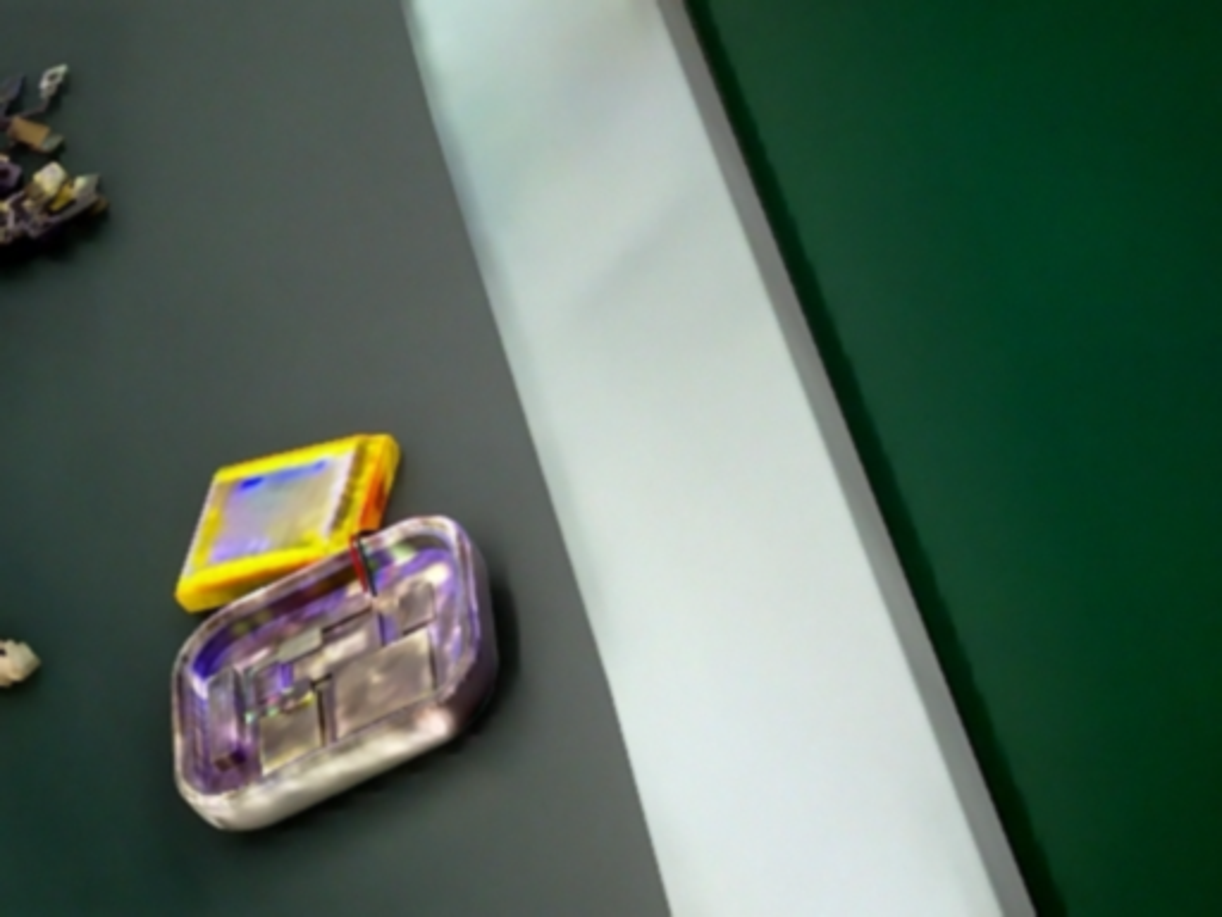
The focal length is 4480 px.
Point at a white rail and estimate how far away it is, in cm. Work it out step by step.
Pixel: (769, 600)
Edges: (558, 520), (839, 411)
Size in pixels = sqrt((839 - 558)^2 + (520 - 411)^2) = 301 px
Actual size ≈ 4.4 cm
Depth = focal length * actual size / size in pixels = 4480 * 4.4 / 301 = 65.5 cm
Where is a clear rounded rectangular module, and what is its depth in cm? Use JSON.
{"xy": [433, 653], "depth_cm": 63.0}
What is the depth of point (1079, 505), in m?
0.624
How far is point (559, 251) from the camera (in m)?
0.690
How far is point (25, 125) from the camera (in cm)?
78.9
